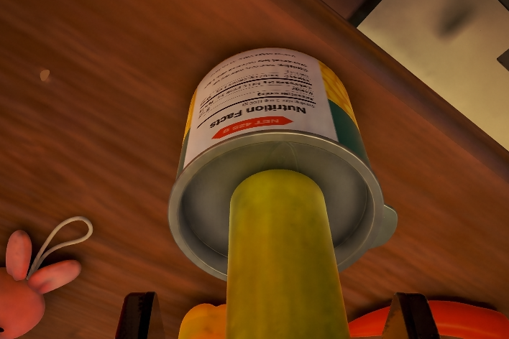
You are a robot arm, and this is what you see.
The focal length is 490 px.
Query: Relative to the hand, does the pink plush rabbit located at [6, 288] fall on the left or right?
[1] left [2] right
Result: [1] left
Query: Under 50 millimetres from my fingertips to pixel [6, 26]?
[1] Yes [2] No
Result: [2] No
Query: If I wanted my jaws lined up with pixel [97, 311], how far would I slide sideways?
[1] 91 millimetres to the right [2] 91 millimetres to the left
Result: [2] 91 millimetres to the left
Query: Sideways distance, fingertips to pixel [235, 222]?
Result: 10 millimetres to the left
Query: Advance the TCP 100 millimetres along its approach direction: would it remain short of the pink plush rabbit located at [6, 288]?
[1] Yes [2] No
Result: [2] No
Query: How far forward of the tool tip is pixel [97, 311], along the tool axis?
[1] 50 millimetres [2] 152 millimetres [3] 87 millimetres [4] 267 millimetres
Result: [3] 87 millimetres
